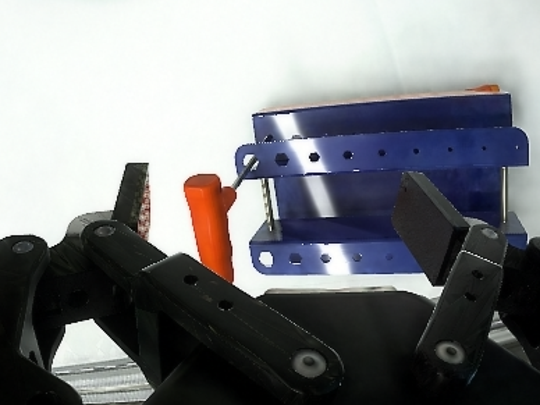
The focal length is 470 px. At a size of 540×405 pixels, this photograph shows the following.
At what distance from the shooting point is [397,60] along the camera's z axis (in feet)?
1.108

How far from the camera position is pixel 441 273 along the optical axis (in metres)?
0.134

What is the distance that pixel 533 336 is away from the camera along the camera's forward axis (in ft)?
0.387

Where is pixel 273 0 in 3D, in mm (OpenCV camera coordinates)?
(5, -158, 347)

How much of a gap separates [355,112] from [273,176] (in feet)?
0.254

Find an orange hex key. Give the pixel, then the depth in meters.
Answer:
[203,210], 0.246 meters

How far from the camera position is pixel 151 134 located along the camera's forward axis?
41.2 centimetres

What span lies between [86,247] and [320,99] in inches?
11.51

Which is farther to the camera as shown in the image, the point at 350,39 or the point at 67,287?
the point at 350,39

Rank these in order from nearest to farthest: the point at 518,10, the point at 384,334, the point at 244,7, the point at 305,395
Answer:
the point at 305,395, the point at 384,334, the point at 518,10, the point at 244,7

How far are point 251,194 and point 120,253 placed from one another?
12.27 inches

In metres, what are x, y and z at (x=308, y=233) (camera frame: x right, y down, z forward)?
(0.027, 0.021, 0.330)

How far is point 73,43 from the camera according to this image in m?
0.403

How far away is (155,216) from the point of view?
1.439 feet

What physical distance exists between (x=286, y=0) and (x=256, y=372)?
33.1 centimetres

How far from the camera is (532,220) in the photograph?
34.2cm

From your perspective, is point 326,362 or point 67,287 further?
point 67,287

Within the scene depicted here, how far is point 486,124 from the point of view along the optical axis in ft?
0.995
